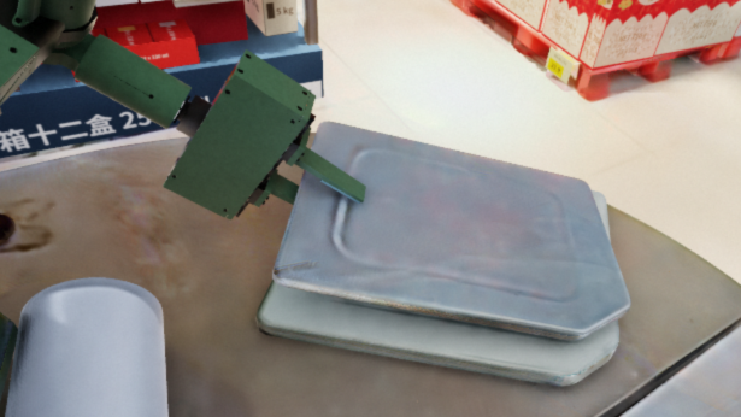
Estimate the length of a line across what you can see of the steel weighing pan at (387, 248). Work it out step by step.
Physical size ≈ 34.7 cm
Edges: (294, 201), (621, 273)
Size in pixels = √((621 − 294)² + (273 − 201)²) = 335 px
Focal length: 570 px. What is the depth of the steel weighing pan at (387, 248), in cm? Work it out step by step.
Depth = focal length × physical size ÷ size in pixels = 570 × 34.7 ÷ 335 = 59.0 cm
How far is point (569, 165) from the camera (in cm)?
215.4
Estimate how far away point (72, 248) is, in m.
0.602
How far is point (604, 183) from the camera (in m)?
2.101
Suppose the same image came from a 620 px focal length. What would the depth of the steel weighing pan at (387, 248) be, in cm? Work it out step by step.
Depth = focal length × physical size ÷ size in pixels = 620 × 34.7 ÷ 335 = 64.2 cm
